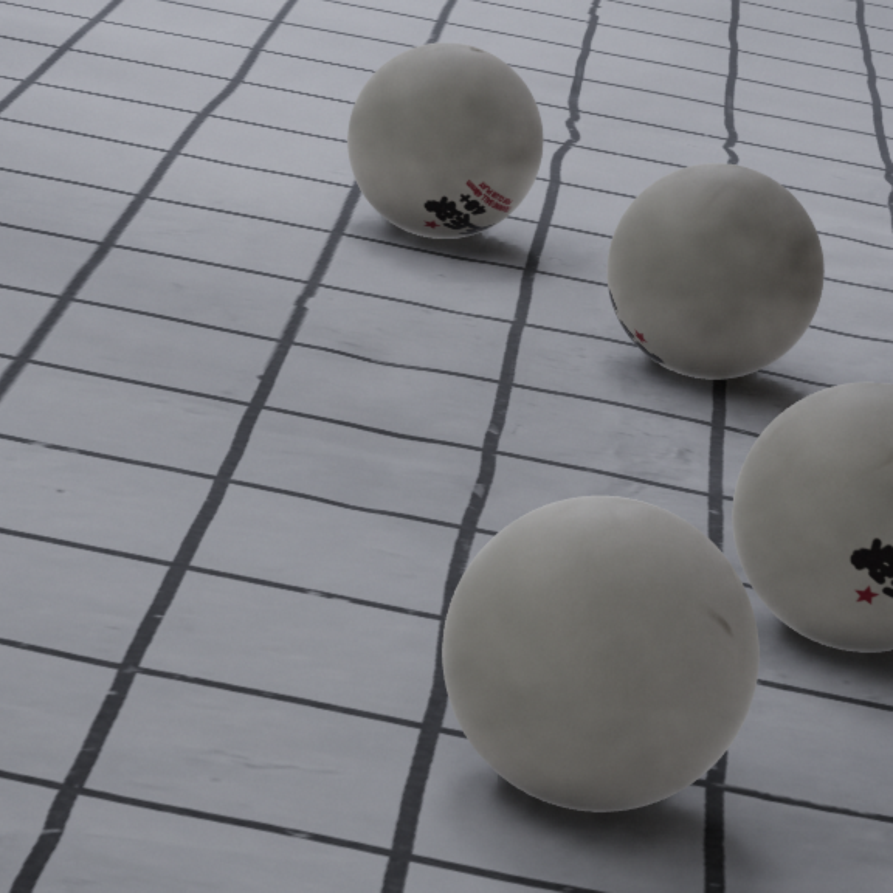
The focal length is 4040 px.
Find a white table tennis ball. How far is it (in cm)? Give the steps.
Location: (557, 647)
Edge pixels: (488, 541), (712, 765)
Size in pixels = √((712 − 488)² + (765 − 541)²) = 317 px
Actual size ≈ 3.9 cm
Distance = focal length × actual size ÷ size in pixels = 4040 × 3.9 ÷ 317 = 49.7 cm
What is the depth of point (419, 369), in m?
0.709
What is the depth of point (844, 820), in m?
0.519
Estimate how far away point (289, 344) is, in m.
0.710
